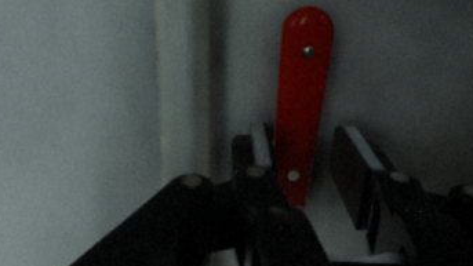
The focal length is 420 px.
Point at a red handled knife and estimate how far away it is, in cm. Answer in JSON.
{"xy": [302, 59], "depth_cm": 15.3}
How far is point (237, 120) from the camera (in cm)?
17.1
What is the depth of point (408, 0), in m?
0.16
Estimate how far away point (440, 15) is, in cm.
15.8
